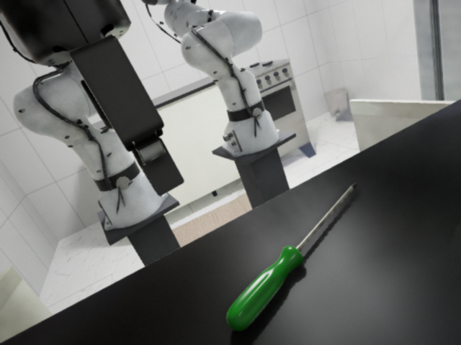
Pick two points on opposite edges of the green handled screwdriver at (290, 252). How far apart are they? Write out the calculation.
Real span ≈ 2.3 cm
Opposite edges: (284, 247), (301, 262)
Span in the image = √((301 − 284)² + (262 − 247)²) = 23 px
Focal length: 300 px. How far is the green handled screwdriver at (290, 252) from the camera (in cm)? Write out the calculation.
Distance = focal length × real span / span in the image = 300 × 2.3 / 23 = 30.0 cm
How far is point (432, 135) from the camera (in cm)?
47.4
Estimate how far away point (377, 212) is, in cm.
36.1
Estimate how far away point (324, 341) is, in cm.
24.6
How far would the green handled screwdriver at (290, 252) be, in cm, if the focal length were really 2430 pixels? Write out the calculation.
Distance = focal length × real span / span in the image = 2430 × 2.3 / 23 = 243.0 cm
